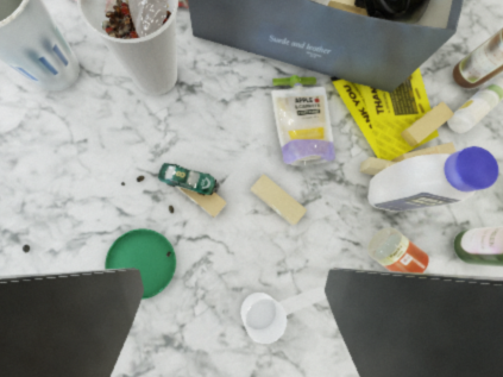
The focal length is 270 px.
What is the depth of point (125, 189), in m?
0.359
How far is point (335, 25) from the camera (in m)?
0.305
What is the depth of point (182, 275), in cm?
34.5
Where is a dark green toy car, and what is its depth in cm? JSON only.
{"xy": [168, 171], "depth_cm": 33.6}
